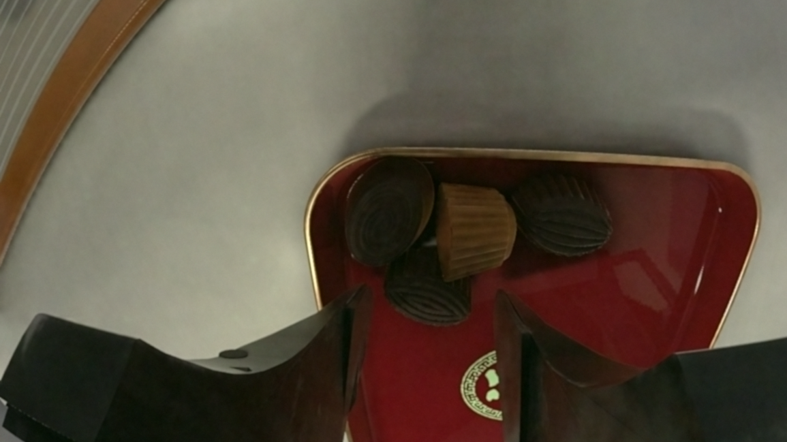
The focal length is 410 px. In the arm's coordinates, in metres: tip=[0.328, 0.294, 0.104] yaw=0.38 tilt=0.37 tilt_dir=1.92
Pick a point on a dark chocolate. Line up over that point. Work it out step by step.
Dark chocolate: pixel (568, 223)
Going straight down, the gripper lands at: (435, 263)
Gap right in the image ≈ 0.042 m
Gap up in the image ≈ 0.025 m
Image right, in the arm's axes = (cos(yaw), sin(yaw)) = (cos(0.38), sin(0.38)) = (0.929, 0.371)
Image up, in the arm's axes = (-sin(yaw), cos(yaw)) = (-0.371, 0.929)
Move = gap right · image right + gap up · image up = 0.042 · (0.929, 0.371) + 0.025 · (-0.371, 0.929) = (0.030, 0.039) m
Goal = tip + move = (0.328, 0.294) + (0.030, 0.039) = (0.358, 0.333) m
Distance to move = √(0.030² + 0.039²) = 0.049 m
Lined up before moving (within 0.02 m)? 0.049 ≥ 0.02, so no
